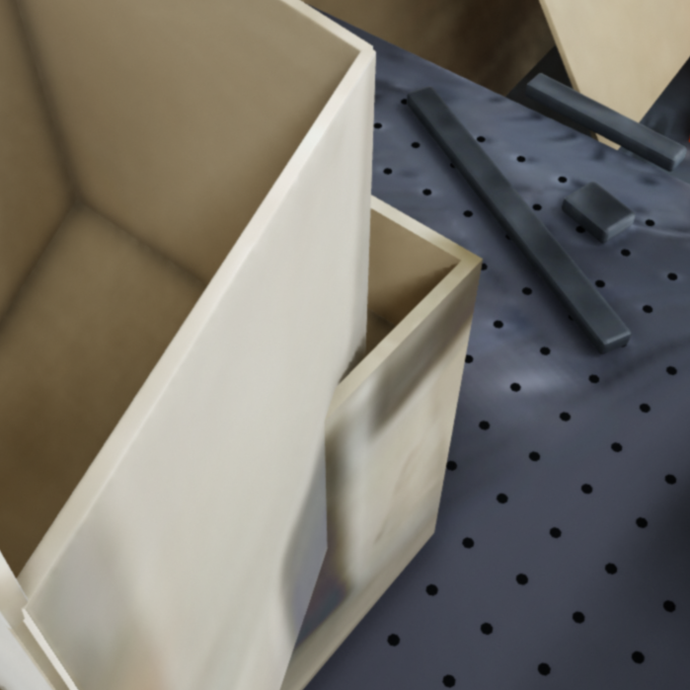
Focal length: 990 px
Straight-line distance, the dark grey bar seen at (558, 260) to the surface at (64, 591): 39 centimetres.
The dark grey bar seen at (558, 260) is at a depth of 47 centimetres.
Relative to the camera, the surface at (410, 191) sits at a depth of 51 centimetres.
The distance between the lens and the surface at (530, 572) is 39 centimetres.
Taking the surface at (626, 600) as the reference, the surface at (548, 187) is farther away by 13 centimetres.
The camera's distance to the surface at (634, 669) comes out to 36 centimetres.
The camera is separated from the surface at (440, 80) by 56 centimetres.
